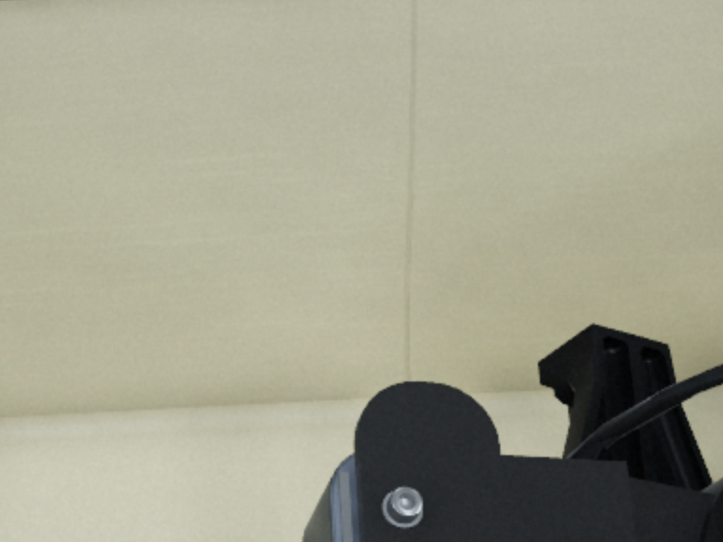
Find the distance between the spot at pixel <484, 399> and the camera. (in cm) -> 88.0
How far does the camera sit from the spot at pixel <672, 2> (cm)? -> 74.1
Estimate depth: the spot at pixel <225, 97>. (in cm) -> 76.0
